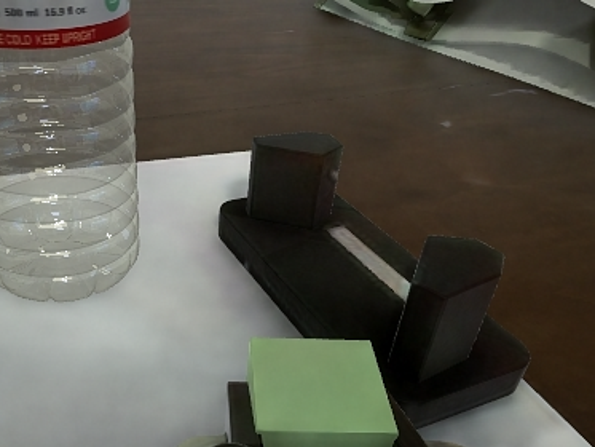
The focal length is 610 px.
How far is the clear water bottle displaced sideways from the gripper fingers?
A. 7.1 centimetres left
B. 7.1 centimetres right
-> A
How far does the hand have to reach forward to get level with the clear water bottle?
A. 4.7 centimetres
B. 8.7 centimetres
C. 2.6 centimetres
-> A
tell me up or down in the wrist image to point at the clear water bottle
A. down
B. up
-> B
